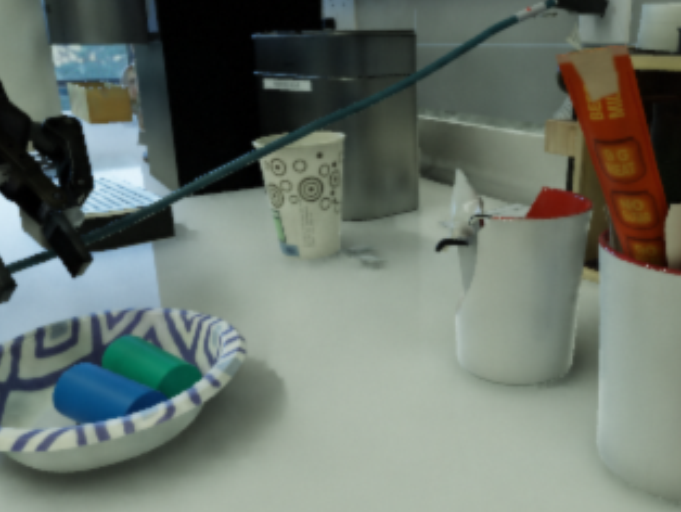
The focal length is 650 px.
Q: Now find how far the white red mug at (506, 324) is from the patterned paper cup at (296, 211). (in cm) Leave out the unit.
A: 29.4
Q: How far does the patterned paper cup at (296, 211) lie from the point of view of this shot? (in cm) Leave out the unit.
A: 62.3
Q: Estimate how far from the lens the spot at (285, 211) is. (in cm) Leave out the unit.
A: 62.8
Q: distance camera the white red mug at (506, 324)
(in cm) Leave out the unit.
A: 37.9
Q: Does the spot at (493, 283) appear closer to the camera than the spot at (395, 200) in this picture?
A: Yes.
